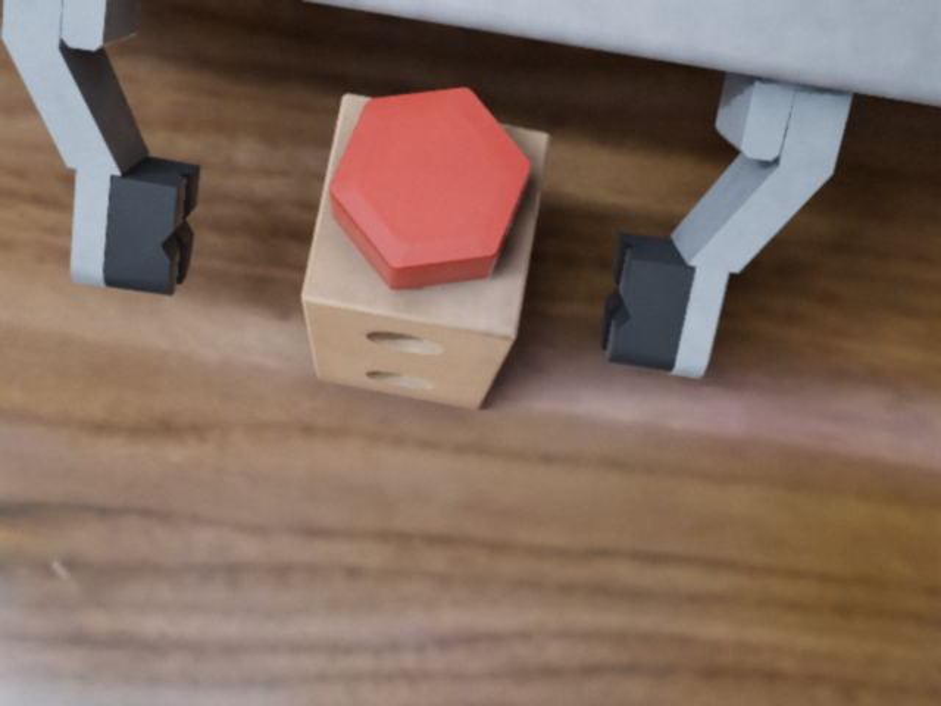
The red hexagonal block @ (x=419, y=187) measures 23 mm across.
